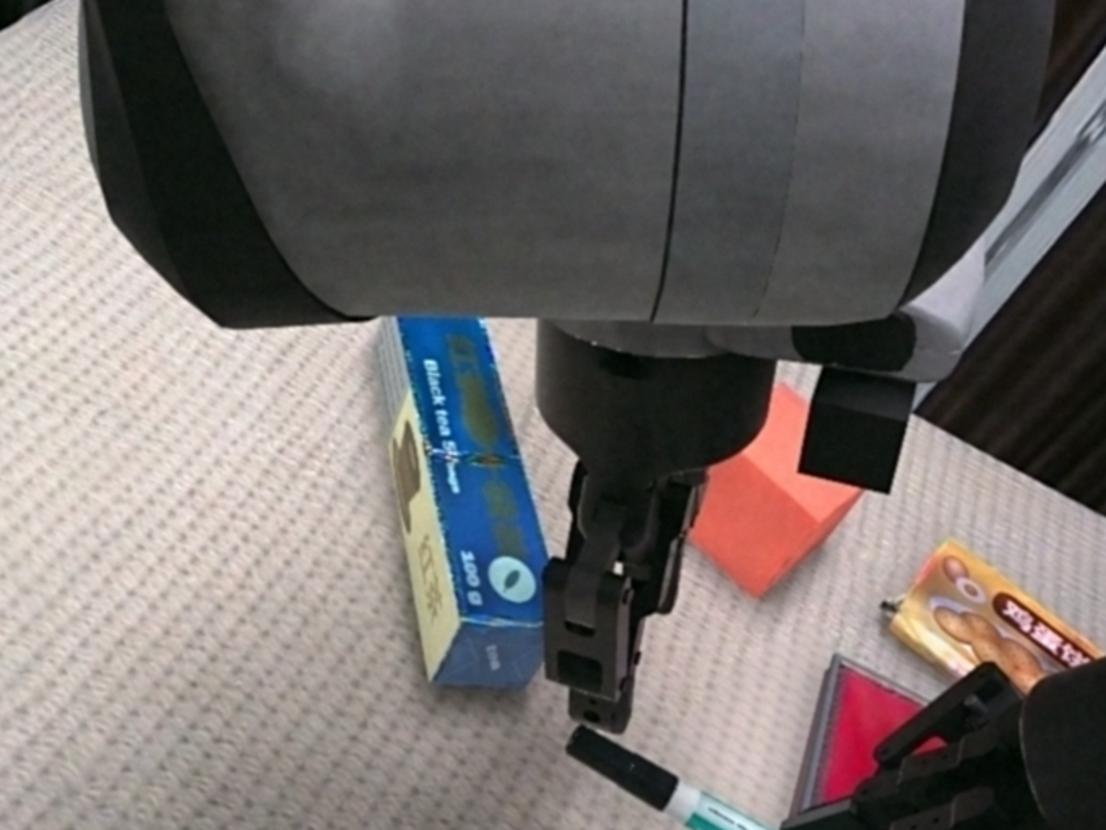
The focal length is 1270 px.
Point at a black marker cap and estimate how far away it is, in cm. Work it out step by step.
Pixel: (608, 765)
Opposite edges: (571, 735), (672, 796)
Span in pixels = sqrt((672 - 571)^2 + (796 - 735)^2) = 118 px
Actual span ≈ 4.5 cm
Depth = focal length * actual span / span in pixels = 1270 * 4.5 / 118 = 48.4 cm
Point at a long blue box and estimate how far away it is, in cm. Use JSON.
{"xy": [460, 507], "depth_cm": 57.5}
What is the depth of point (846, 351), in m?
0.336
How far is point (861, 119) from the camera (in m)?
0.209
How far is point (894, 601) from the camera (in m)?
0.671
